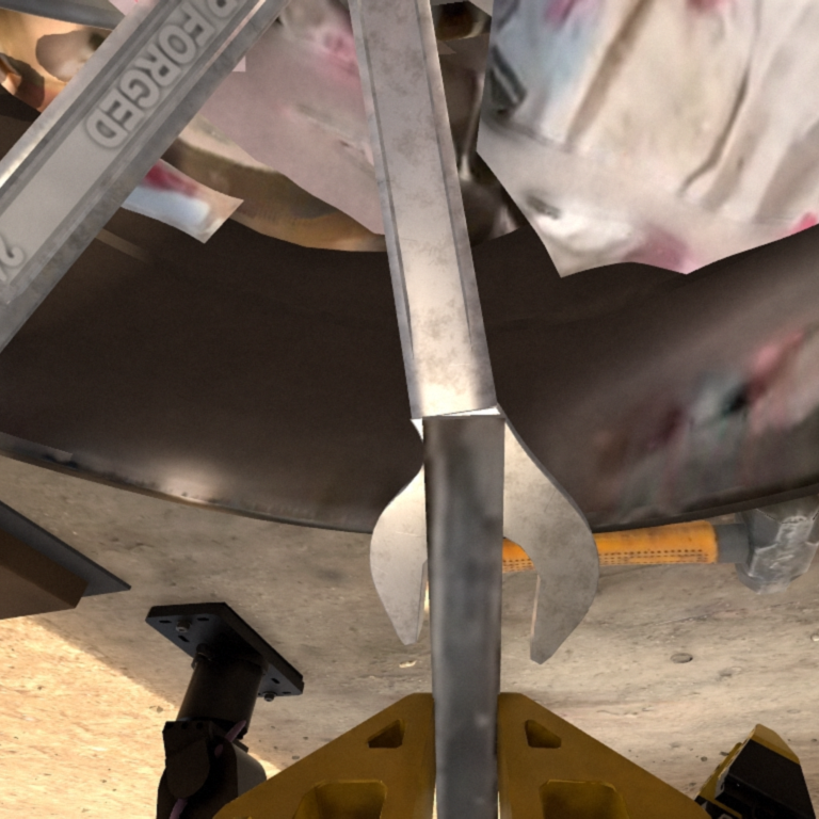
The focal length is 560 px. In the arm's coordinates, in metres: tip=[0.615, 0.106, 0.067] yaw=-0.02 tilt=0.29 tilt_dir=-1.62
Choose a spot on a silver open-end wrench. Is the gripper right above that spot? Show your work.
Silver open-end wrench: at (544, 511)
Going straight down, the gripper lands at: (470, 527)
Gap right in the image ≈ 0.017 m
Gap up in the image ≈ 0.004 m
Image right, in the arm's axes = (cos(yaw), sin(yaw)) = (cos(-0.02), sin(-0.02)) = (1.000, -0.020)
Image up, in the arm's axes = (-sin(yaw), cos(yaw)) = (0.020, 1.000)
Move = gap right · image right + gap up · image up = 0.017 · (1.000, -0.020) + 0.004 · (0.020, 1.000) = (0.017, 0.004) m
New position = tip + move = (0.615, 0.106) + (0.017, 0.004) = (0.632, 0.110) m
Distance to move = √(0.017² + 0.004²) = 0.017 m
Lined up (within 0.02 m)? 0.017 < 0.02, so yes
